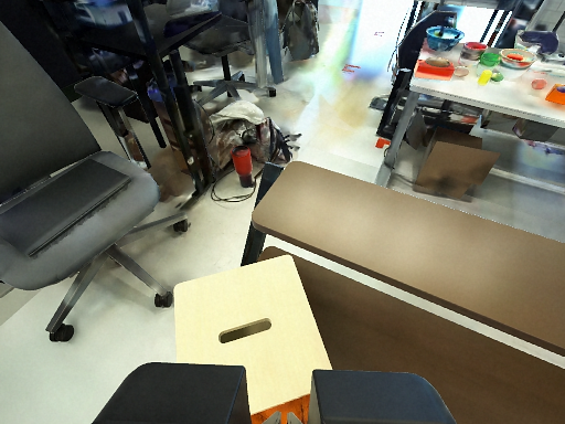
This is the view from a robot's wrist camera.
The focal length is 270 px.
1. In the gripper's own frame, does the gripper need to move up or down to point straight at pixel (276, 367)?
down
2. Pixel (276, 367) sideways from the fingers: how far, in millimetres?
11 mm to the left
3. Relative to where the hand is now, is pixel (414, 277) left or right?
right
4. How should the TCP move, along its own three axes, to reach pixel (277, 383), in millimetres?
10 mm to the left, 88 mm down and 109 mm forward
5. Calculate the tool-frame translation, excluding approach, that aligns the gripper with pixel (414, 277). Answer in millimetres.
145 mm to the right and 12 mm down
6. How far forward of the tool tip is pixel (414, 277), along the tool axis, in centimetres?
~18.4 cm
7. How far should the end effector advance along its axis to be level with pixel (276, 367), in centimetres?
~12.0 cm
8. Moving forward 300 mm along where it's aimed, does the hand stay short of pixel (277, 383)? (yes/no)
no
